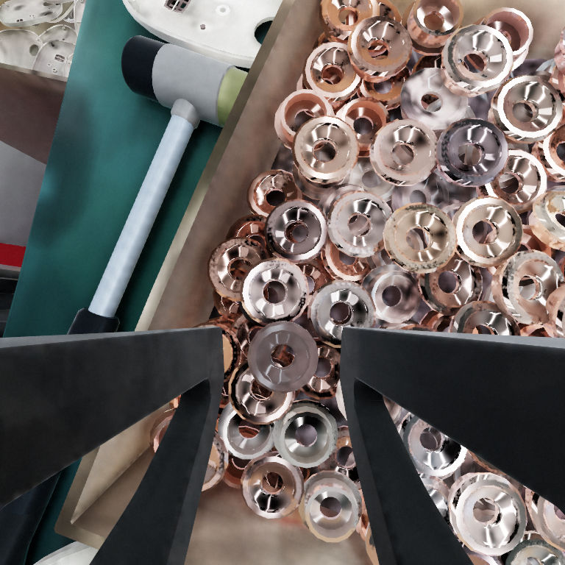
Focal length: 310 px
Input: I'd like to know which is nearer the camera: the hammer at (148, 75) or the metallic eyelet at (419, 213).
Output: The metallic eyelet
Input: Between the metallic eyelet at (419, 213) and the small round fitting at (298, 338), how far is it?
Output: 0.051m
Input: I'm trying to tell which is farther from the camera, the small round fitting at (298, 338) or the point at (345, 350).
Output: The small round fitting at (298, 338)
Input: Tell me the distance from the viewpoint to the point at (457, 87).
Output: 0.092m
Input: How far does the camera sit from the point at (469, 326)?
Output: 0.090m
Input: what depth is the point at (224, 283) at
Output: 0.100m
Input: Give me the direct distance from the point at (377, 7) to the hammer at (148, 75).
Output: 0.100m
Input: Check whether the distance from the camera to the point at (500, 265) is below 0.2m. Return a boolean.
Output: True
